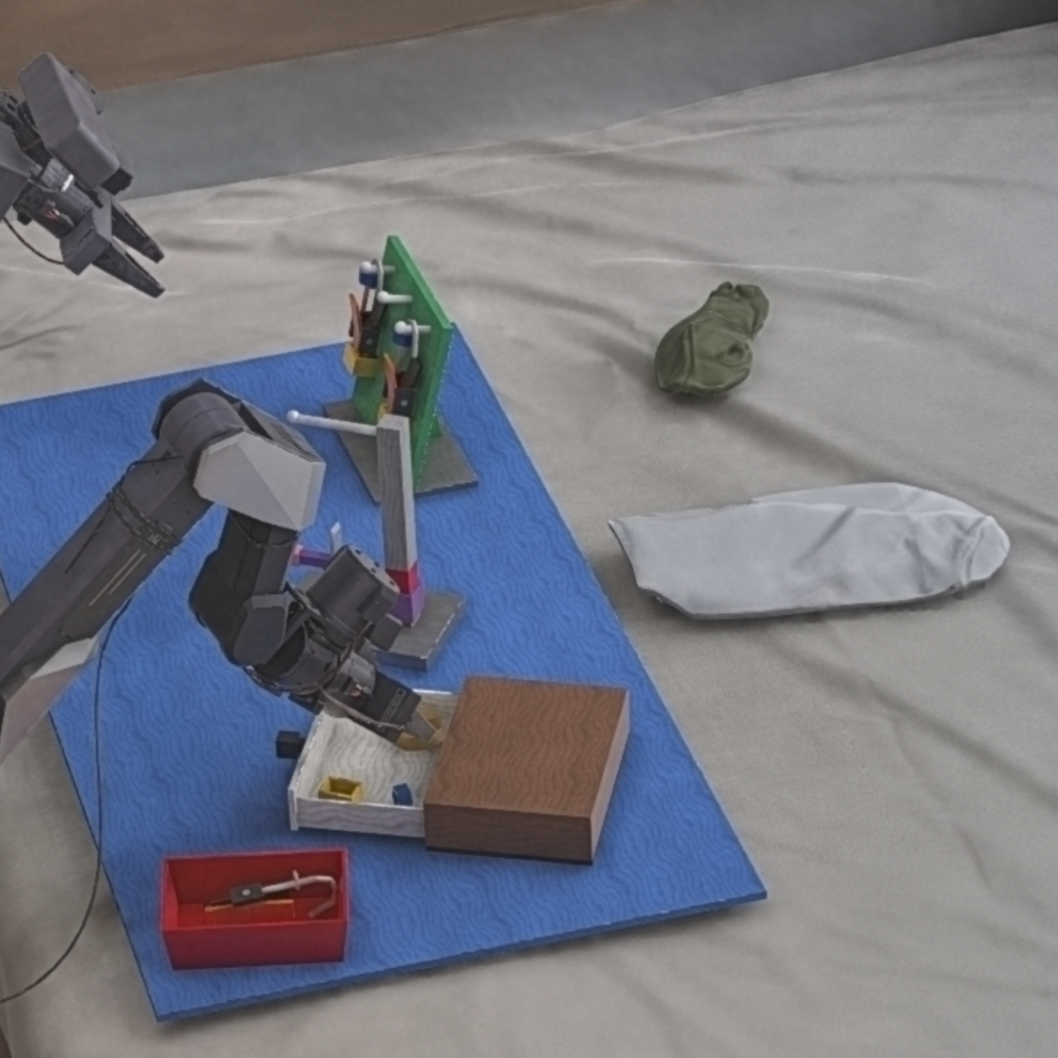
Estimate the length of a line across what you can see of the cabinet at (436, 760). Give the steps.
Physical span ≈ 29.4 cm
Edge pixels: (276, 746), (617, 777)
Span in pixels = sqrt((617 - 276)^2 + (777 - 746)^2) = 342 px
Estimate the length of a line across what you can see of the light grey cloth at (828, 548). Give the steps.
Physical span ≈ 33.6 cm
Edge pixels: (632, 568), (1004, 531)
Span in pixels = sqrt((1004 - 632)^2 + (568 - 531)^2) = 374 px
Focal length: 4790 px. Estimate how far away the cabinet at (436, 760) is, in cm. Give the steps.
Depth = focal length * physical span / span in pixels = 4790 * 29.4 / 342 = 411.8 cm
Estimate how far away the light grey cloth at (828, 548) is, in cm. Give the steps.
Depth = focal length * physical span / span in pixels = 4790 * 33.6 / 374 = 430.3 cm
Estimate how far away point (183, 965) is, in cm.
386.3
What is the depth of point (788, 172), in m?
4.921
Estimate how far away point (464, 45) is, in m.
5.171
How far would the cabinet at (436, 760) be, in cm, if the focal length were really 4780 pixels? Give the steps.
Depth = focal length * physical span / span in pixels = 4780 * 29.4 / 342 = 410.9 cm
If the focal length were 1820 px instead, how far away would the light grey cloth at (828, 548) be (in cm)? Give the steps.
Depth = focal length * physical span / span in pixels = 1820 * 33.6 / 374 = 163.5 cm
